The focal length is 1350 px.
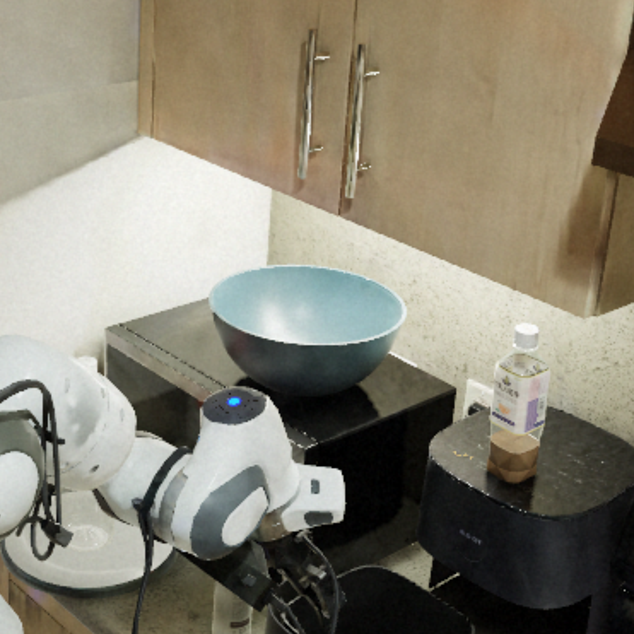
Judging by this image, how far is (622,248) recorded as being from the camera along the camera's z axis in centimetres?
156.7

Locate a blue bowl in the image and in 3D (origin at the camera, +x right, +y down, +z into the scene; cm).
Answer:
(308,356), at (-1.2, 5.4, 188.3)

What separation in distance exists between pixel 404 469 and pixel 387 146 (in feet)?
1.796

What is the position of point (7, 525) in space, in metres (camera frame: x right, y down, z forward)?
(-0.242, 0.163, 1.054)

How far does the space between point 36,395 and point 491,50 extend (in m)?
0.727

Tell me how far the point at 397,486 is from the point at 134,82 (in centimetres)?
73.9

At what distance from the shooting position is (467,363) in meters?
2.129

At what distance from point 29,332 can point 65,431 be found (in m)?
0.983

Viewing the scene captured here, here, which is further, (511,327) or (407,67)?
(511,327)

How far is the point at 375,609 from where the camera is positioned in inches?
75.27

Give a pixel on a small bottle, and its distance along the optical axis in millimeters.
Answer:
(511, 453), 1773 millimeters

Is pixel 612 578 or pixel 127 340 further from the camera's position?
pixel 127 340

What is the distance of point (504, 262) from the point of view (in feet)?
5.358

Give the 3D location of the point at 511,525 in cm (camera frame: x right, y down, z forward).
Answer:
(24.9, 26.7, 175.9)

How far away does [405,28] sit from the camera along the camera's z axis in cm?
165.8

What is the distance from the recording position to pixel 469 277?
2.083 meters

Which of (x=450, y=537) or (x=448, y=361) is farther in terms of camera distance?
(x=448, y=361)

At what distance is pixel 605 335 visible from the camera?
1.922 m

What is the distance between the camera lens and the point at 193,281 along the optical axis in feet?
7.615
